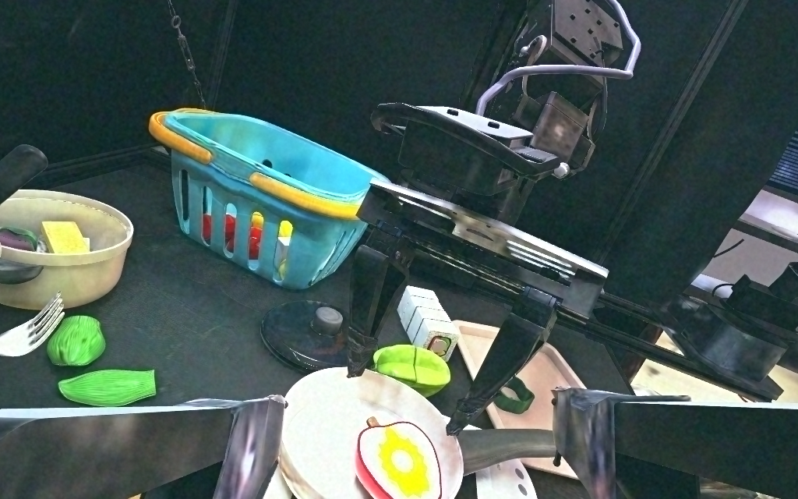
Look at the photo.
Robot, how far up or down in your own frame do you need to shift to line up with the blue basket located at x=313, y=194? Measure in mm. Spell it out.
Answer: fifty-five millimetres up
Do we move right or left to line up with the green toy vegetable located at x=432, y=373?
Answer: right
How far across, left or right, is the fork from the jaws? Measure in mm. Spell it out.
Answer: one hundred ninety-nine millimetres left
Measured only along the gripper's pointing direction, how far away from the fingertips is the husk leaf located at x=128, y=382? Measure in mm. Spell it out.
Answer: two hundred seven millimetres
